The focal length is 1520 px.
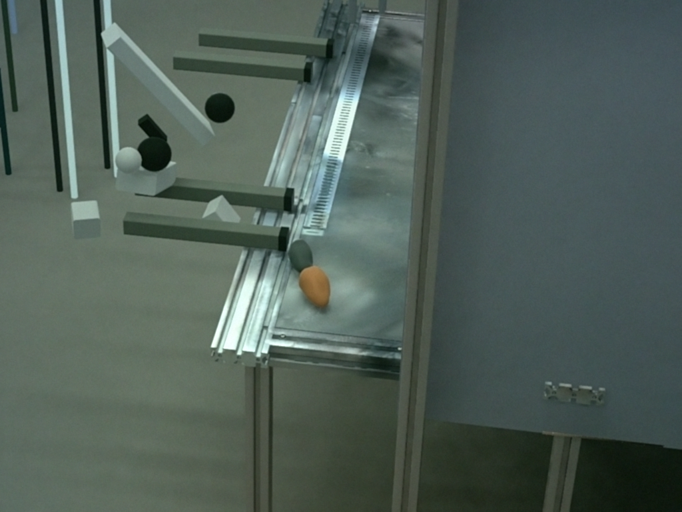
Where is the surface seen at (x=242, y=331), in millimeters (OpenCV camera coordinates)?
(-156, 119, 2397)

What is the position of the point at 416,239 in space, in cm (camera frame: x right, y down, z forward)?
(10.6, -2.3, 213.7)

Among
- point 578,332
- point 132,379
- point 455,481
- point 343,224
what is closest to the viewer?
point 578,332

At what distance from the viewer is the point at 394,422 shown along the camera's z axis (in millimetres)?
3375

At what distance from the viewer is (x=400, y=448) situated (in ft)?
7.756

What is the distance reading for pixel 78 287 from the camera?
3.744 metres

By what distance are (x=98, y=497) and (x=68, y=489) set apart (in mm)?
66

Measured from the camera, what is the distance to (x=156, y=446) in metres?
3.286

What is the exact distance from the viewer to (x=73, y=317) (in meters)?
3.644

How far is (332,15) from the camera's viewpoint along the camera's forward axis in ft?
10.852

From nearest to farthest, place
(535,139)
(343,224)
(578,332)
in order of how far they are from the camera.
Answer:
(535,139) < (578,332) < (343,224)

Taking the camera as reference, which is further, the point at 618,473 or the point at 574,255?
the point at 618,473

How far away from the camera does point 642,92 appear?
202.1cm

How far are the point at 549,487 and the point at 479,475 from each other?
805 mm

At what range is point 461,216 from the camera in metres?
2.170

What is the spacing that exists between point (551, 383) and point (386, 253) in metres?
0.416

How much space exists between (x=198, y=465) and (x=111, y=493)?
19.5 centimetres

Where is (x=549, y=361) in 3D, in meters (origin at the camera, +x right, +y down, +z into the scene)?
(0.313, 0.158, 2.294)

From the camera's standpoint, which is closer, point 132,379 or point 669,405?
point 669,405

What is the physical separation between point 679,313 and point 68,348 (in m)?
1.752

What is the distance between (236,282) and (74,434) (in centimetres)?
96.7

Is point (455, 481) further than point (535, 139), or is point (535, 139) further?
point (455, 481)

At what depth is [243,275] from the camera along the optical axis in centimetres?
253.2
